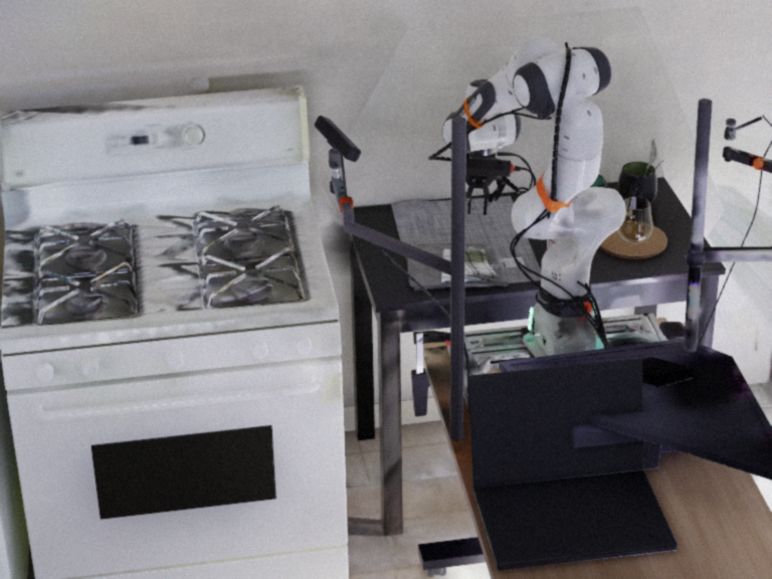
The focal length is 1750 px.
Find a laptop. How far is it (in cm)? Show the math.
Location: (535, 520)
Edges: (558, 367), (580, 560)
Size in pixels = √((580 - 558)² + (560 - 367)²) = 194 px
Physical size ≈ 40.7 cm
Depth = focal length · physical size / size in pixels = 1750 · 40.7 / 194 = 367.1 cm
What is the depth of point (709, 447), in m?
3.578
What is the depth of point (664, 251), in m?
4.507
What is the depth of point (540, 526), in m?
3.577
